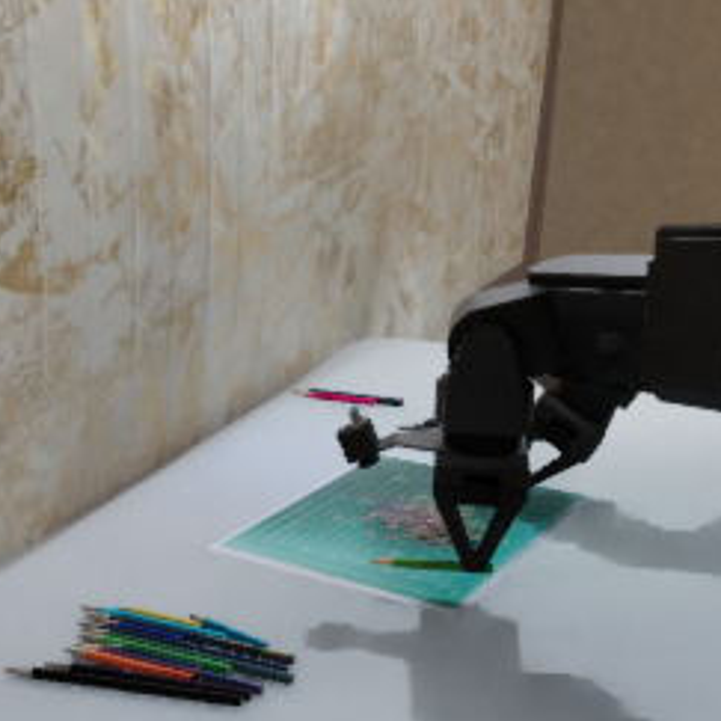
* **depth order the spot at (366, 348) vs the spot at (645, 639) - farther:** the spot at (366, 348)
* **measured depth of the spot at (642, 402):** 1533 mm
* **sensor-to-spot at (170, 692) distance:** 775 mm
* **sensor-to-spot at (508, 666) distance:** 851 mm
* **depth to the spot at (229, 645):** 843 mm
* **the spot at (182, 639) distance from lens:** 849 mm
